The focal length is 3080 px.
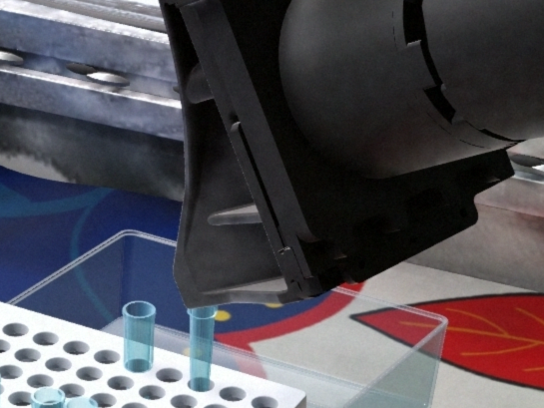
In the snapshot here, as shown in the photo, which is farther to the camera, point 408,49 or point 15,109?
point 15,109

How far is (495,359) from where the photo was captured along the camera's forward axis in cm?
103.0

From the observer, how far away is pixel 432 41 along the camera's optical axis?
0.741 metres

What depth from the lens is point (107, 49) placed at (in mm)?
1077

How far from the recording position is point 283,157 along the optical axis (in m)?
0.782

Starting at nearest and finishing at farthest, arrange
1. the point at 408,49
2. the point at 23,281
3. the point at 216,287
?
the point at 408,49
the point at 216,287
the point at 23,281

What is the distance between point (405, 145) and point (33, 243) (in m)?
0.338

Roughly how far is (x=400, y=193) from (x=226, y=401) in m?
0.117

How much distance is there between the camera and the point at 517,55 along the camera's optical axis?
72.3cm

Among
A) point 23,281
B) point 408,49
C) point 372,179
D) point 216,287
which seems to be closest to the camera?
point 408,49

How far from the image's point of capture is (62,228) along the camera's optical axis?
1094 mm

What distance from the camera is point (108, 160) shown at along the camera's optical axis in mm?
1114

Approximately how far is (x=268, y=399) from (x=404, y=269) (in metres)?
0.190

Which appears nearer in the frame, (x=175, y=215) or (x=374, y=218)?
(x=374, y=218)

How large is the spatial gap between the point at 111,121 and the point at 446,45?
366 millimetres

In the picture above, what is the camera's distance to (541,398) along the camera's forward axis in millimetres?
1010

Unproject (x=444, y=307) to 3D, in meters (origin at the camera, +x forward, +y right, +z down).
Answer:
(1.058, 0.059, 0.036)

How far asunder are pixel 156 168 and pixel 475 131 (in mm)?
366

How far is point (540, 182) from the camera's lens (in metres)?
1.039

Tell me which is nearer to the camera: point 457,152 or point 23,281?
point 457,152

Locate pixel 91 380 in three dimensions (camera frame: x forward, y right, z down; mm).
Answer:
(939, -55, 54)

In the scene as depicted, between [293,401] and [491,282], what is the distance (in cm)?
19.3

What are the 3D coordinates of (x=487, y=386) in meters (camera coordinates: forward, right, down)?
(1.016, 0.071, 0.060)
